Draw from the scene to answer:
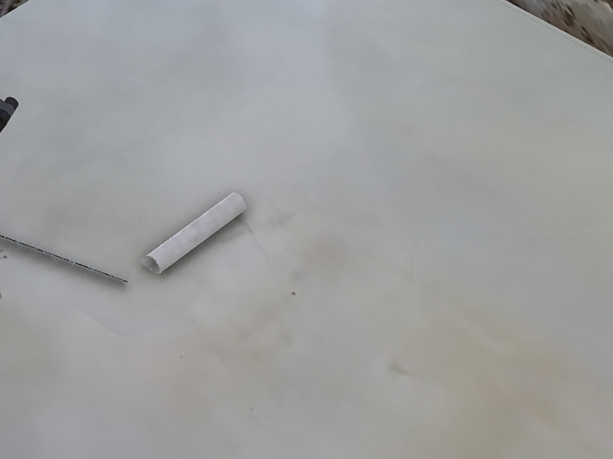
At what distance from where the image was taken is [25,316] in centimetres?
153.2

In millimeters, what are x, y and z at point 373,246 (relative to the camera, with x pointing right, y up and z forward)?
(59, -16, 1602)

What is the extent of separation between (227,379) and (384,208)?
0.245 meters

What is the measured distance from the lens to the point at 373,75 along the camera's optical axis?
176.2 cm

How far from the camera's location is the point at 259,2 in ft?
6.016

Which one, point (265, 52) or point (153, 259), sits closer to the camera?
point (153, 259)

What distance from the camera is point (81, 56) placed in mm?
1766

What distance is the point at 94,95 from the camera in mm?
1728

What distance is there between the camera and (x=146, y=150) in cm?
167.7

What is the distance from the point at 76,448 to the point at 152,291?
17.8cm

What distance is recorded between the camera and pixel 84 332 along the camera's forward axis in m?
1.521

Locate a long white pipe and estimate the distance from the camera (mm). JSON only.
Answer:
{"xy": [193, 236], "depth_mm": 1579}

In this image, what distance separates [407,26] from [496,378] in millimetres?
458

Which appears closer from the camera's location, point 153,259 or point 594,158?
point 153,259

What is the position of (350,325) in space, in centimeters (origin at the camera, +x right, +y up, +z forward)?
(3.8, -8.3, 153.7)

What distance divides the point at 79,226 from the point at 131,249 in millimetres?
55

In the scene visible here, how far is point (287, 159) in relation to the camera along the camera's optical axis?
1.676 meters

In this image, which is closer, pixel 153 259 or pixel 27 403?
pixel 27 403
